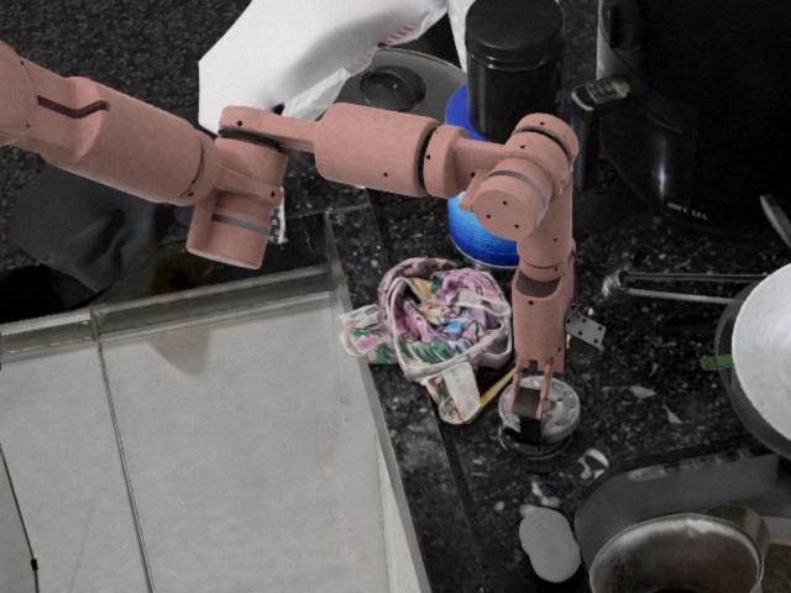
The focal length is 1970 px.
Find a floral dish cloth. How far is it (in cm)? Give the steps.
Location: (439, 330)
Opposite edges: (379, 286), (497, 368)
Size in pixels = √((497 − 379)² + (368 − 286)²) = 144 px
True size ≈ 14.1 cm
Distance from the camera = focal length × true size ÷ size in pixels = 1970 × 14.1 ÷ 144 = 192.9 cm
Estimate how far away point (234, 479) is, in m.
2.401
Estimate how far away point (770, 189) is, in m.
2.003
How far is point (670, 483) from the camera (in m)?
1.897
